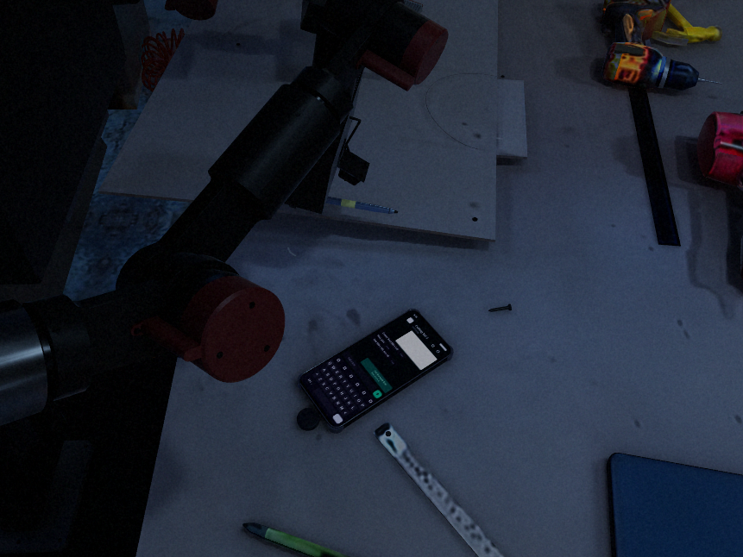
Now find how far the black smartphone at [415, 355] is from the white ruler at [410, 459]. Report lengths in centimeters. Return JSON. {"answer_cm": 11.5}
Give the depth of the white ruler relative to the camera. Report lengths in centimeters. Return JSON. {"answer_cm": 71.4}
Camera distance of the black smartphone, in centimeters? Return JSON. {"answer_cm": 78.9}
